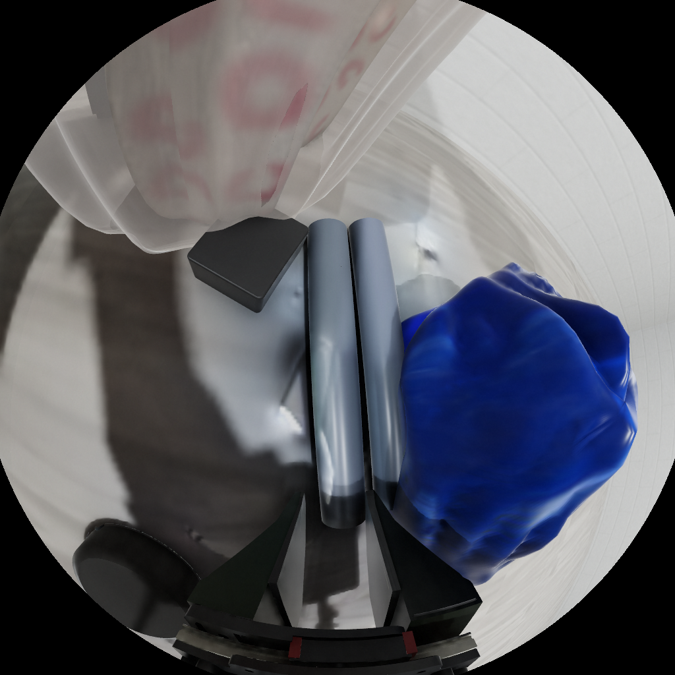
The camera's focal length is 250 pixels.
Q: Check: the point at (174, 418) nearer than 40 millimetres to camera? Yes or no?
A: No
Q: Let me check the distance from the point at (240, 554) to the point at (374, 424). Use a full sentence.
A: The distance separating the point at (240, 554) and the point at (374, 424) is roughly 88 millimetres.
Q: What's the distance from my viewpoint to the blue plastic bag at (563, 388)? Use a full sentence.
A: The blue plastic bag at (563, 388) sits 42 millimetres from the camera.
